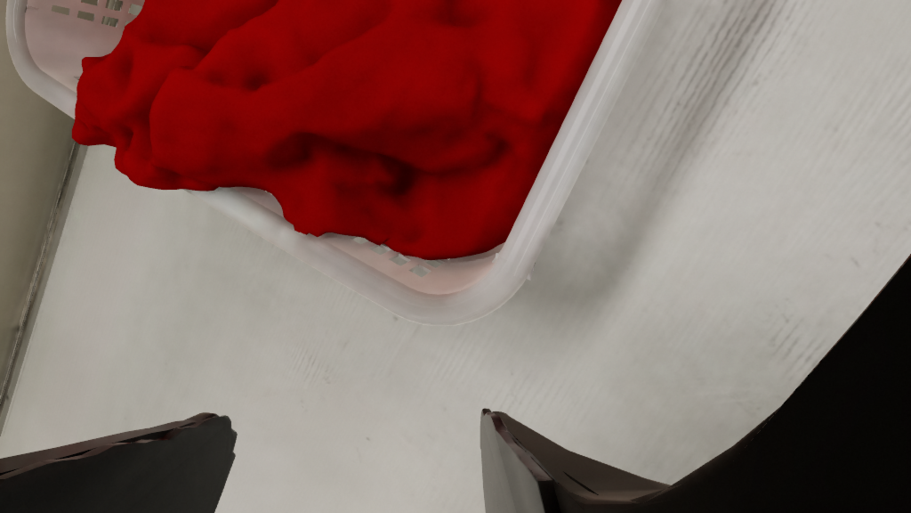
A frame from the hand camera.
Seen from the wrist camera, the white plastic basket seen at 483,294 is offset from the fingertips by 3.1cm right.
Straight-line range from the fingertips to the point at 463,384: 22.3cm.
The forward offset of the white plastic basket seen at 483,294 from the gripper's fingertips along the approach axis is 8.0cm.
The lateral offset of the point at 596,352 from the gripper fingertips is 10.0cm right.
Relative to the jaws, the side-to-side position of the point at 751,283 is 16.9cm right.
The approach-axis offset between the TCP and the point at 596,352 is 14.4cm.
